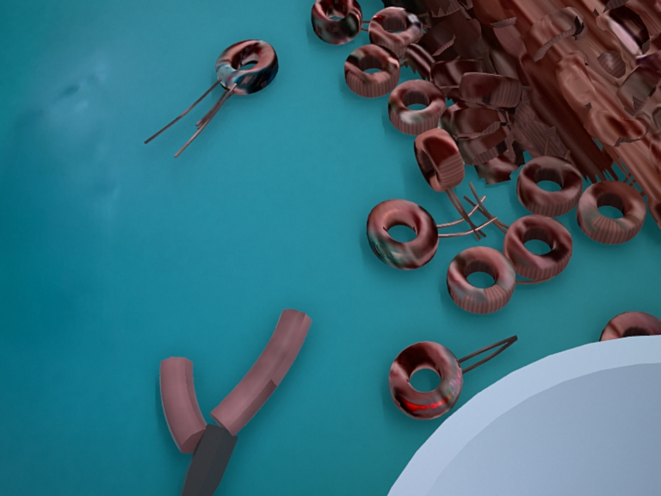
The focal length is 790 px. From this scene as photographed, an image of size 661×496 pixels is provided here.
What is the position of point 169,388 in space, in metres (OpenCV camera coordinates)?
(-0.060, 0.052, 0.294)

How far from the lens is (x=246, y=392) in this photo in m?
0.289

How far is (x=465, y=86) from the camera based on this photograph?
34.2cm

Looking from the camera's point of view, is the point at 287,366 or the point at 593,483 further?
the point at 287,366

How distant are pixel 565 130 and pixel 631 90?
0.032 meters

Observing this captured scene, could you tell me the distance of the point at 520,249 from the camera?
313 mm

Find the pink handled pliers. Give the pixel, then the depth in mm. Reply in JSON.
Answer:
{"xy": [213, 439], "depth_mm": 282}

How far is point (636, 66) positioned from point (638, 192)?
5.1 centimetres

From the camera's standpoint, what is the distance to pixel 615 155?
0.323m

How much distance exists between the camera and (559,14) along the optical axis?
0.319 m

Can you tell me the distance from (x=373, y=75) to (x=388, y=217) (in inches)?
3.16

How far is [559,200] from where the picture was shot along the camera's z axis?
12.74 inches

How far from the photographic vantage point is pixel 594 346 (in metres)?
0.159

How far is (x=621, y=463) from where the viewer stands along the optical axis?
0.647 feet

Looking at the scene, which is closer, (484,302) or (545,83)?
(484,302)

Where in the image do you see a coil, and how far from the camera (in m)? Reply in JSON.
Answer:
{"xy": [534, 226], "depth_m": 0.319}

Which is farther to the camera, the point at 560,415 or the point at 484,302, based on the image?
the point at 484,302

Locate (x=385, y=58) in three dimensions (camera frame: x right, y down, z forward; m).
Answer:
(0.026, -0.091, 0.377)

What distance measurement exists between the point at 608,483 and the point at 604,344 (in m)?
0.067
